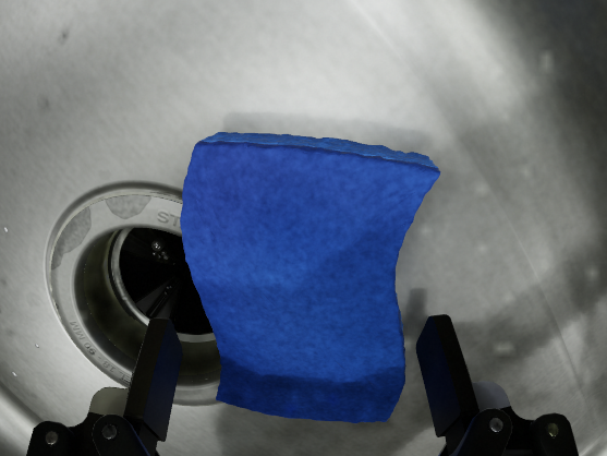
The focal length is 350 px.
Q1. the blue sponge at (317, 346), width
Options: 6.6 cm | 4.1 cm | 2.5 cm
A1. 6.6 cm

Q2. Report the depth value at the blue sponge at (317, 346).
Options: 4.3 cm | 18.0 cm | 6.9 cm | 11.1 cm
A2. 11.1 cm

